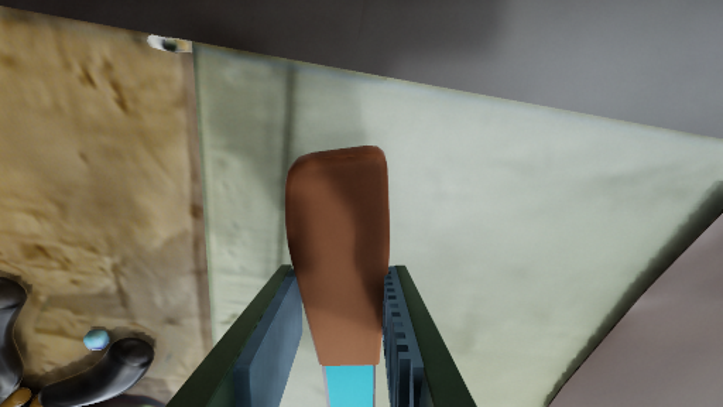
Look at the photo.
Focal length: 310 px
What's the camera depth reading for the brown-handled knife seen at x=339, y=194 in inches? 3.1
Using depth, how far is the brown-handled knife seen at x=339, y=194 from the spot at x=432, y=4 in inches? 2.8
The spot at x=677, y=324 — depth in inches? 6.6
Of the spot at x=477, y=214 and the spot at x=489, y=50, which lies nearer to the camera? spot at x=489, y=50
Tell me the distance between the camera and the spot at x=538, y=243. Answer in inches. 5.8
